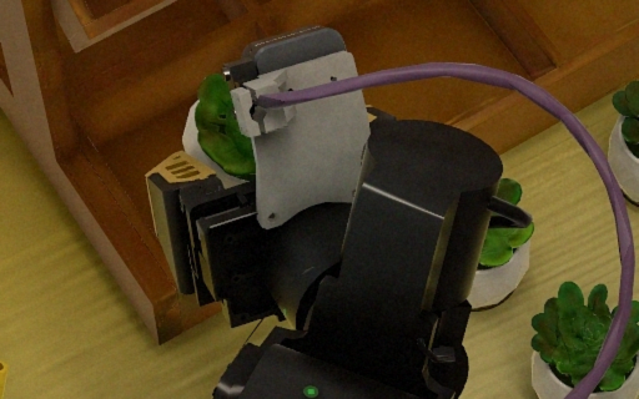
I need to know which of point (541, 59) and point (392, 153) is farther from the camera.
My answer is point (541, 59).
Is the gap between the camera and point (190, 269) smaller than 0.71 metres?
no
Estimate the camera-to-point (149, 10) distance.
The depth is 1.25 metres.
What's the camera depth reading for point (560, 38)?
About 1.46 metres from the camera.
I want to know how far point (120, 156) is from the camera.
I'd say 1.43 metres.
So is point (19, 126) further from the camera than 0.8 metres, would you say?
yes
